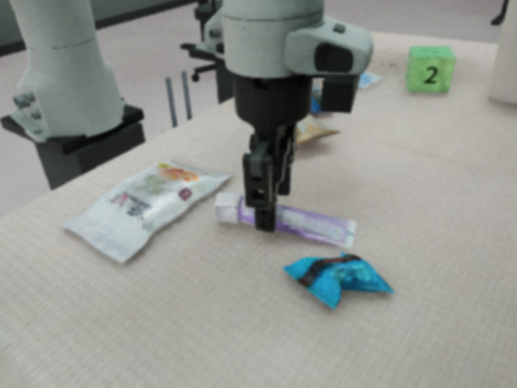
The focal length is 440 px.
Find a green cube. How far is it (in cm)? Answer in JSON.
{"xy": [426, 73], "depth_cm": 80.4}
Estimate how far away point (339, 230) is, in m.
0.497
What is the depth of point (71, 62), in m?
0.678
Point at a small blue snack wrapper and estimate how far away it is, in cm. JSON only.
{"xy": [319, 269], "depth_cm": 42.3}
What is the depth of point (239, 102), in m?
0.413
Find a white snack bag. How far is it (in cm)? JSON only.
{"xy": [139, 197], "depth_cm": 53.9}
